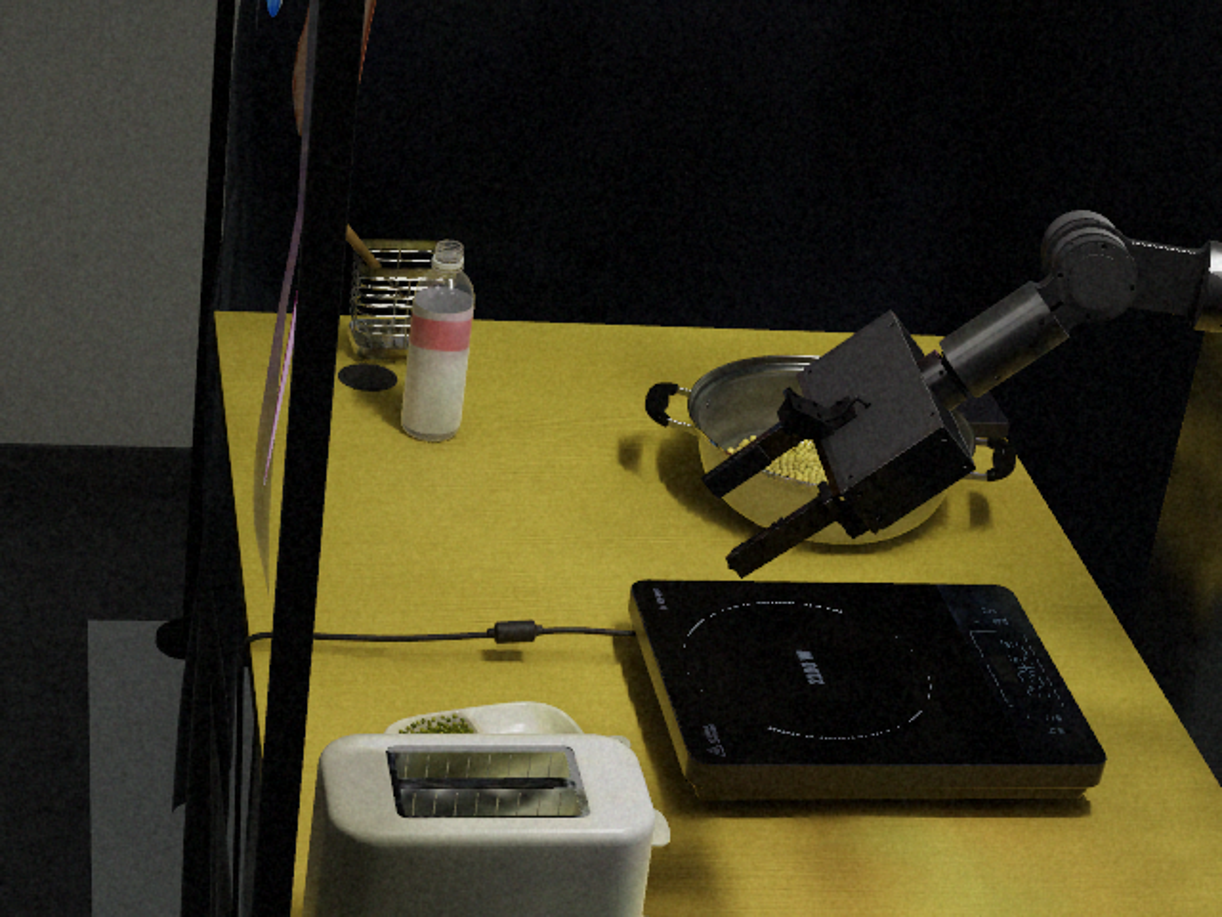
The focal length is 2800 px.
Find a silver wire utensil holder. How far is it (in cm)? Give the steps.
Location: (386, 344)
Opposite edges: (388, 358), (396, 238)
Span in the image = sqrt((396 - 388)^2 + (358 - 238)^2) = 120 px
True span: about 12.9 cm
Distance from the camera = focal length * true span / span in the image = 2800 * 12.9 / 120 = 301.0 cm
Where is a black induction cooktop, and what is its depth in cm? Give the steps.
Location: (969, 709)
Opposite edges: (655, 689), (1068, 689)
Span in the image = 1068 - 655 = 413 px
True span: about 36.0 cm
Distance from the camera = focal length * true span / span in the image = 2800 * 36.0 / 413 = 244.1 cm
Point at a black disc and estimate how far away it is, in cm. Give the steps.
Location: (379, 379)
Opposite edges: (338, 377), (396, 377)
Span in the image = 396 - 338 = 58 px
True span: about 6.0 cm
Distance from the camera = focal length * true span / span in the image = 2800 * 6.0 / 58 = 289.7 cm
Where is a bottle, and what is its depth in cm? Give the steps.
Location: (436, 409)
Opposite edges: (428, 441), (450, 241)
Span in the image = sqrt((450 - 428)^2 + (441 - 241)^2) = 201 px
True span: about 19.9 cm
Distance from the camera = focal length * true span / span in the image = 2800 * 19.9 / 201 = 277.2 cm
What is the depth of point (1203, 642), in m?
2.60
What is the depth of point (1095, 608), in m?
2.62
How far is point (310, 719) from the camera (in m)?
2.30
